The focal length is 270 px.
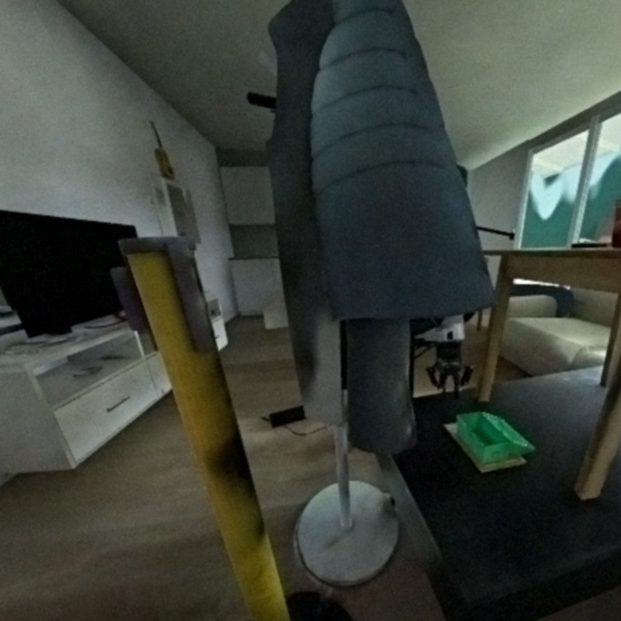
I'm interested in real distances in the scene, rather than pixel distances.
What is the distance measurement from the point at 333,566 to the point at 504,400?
2.625 ft

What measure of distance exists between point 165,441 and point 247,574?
1.361 m

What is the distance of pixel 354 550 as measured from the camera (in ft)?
2.538

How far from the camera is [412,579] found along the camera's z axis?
66.9 cm

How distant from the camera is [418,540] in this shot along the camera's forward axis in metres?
0.523

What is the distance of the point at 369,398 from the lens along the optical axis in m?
0.566

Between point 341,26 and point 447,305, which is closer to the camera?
point 447,305

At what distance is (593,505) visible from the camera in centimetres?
42.4

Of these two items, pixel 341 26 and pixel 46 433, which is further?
pixel 46 433

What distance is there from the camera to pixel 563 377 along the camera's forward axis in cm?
91.5

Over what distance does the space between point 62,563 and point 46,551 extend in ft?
0.353

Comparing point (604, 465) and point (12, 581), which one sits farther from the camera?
point (12, 581)

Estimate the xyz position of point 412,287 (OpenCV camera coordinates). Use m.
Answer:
(0.182, -0.032, 0.425)

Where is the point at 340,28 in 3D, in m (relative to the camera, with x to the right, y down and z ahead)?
(0.067, -0.443, 0.484)

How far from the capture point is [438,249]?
1.356ft

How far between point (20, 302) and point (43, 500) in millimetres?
893

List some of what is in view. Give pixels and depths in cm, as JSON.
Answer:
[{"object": "green box", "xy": [474, 431], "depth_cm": 68.7}, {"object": "television", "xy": [23, 272], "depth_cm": 158.5}, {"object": "blue grey quilted jacket", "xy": [365, 194], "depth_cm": 45.4}, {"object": "coat rack", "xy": [344, 554], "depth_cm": 77.0}]

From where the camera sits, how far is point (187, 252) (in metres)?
0.337
